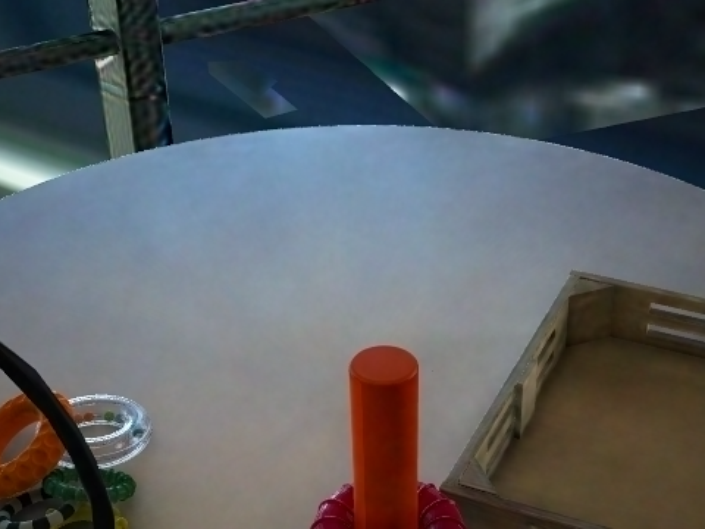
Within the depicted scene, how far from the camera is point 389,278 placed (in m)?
1.227

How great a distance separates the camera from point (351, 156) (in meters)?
1.414

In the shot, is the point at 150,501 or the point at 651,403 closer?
the point at 150,501

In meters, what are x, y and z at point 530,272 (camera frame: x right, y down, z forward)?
(0.153, 0.007, 1.230)

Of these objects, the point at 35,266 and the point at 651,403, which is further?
the point at 35,266

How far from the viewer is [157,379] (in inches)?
43.85

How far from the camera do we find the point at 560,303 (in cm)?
109.4

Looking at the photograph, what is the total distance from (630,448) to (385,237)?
347 mm

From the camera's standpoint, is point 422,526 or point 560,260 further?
point 560,260

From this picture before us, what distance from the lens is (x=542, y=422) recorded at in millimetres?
1052

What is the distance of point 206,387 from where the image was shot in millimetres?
1104

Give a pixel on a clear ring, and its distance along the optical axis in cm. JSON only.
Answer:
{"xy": [129, 425], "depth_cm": 102.2}

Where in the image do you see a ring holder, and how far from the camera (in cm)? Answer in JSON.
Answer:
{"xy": [385, 481], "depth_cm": 82.2}

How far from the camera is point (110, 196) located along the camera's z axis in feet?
4.457

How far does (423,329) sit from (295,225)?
0.658ft

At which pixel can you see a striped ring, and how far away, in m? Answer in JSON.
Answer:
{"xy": [27, 500], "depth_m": 0.988}

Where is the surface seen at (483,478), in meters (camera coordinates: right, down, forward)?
(0.085, 0.138, 0.929)

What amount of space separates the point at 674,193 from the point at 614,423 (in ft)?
1.179

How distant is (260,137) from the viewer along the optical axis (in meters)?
1.453

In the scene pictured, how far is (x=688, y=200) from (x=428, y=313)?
30.4 centimetres
